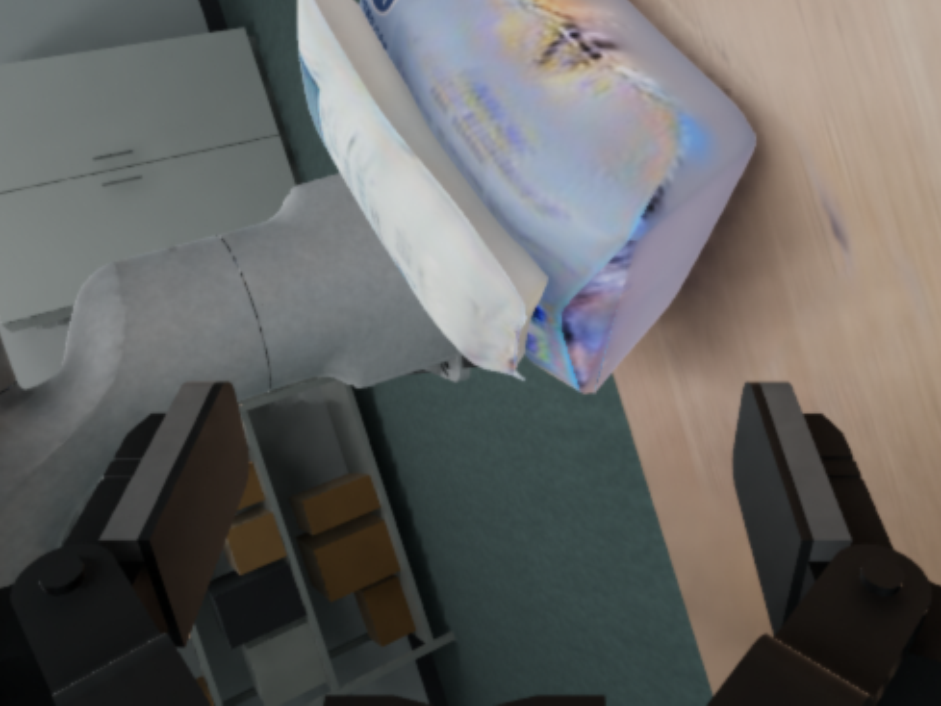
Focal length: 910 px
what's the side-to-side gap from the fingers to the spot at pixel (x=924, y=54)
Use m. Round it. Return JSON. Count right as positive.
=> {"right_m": 0.13}
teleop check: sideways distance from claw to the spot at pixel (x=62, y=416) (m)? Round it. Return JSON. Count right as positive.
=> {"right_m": -0.26}
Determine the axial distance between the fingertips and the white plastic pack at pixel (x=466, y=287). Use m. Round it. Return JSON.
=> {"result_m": 0.16}
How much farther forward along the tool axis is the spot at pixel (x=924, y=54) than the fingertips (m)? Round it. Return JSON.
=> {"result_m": 0.15}
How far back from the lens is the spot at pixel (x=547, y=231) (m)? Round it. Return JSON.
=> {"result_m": 0.33}
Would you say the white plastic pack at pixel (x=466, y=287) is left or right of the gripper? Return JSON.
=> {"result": "left"}
